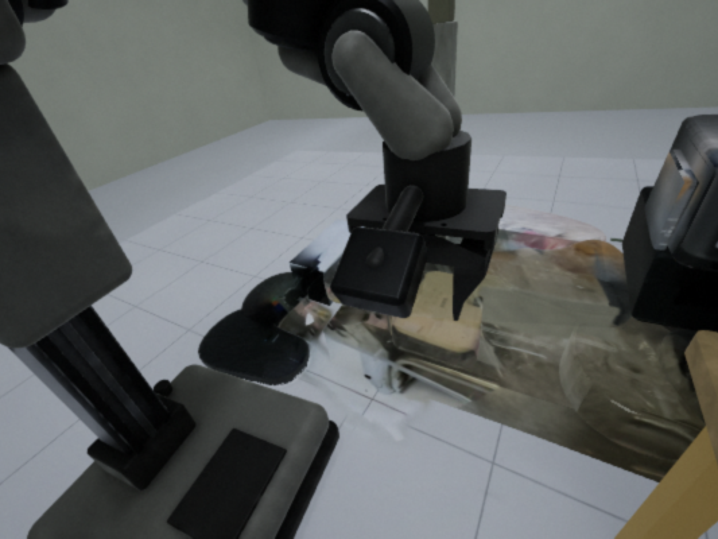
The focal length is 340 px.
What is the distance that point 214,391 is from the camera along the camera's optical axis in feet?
2.886

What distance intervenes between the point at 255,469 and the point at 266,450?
4.1cm

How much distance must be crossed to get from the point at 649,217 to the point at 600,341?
0.289 meters

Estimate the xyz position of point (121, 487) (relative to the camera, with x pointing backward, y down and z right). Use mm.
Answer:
(-703, 455, -498)

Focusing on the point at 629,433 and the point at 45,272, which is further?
the point at 629,433

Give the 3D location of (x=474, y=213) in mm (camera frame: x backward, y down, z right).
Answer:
(-228, -37, 76)

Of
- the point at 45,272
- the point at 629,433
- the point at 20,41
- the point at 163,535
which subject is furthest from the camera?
the point at 629,433

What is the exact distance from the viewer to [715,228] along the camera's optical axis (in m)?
0.552

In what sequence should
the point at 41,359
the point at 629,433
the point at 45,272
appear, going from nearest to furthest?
the point at 45,272 < the point at 41,359 < the point at 629,433

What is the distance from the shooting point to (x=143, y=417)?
2.187ft

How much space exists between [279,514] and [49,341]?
0.507m

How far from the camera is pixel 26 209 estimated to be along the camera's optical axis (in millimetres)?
370

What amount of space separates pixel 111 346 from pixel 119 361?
35mm

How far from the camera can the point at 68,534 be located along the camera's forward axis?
2.102ft

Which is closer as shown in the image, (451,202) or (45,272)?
(451,202)

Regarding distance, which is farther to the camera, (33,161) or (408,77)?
(33,161)

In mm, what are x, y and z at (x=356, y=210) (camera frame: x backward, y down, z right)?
(-254, -44, -2)

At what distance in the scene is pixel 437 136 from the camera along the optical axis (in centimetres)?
19.5

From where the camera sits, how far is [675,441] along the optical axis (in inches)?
25.81

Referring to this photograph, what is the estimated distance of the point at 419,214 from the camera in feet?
0.737

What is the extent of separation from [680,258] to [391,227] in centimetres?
67.8

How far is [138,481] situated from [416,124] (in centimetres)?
84.7

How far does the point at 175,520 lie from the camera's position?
2.085ft
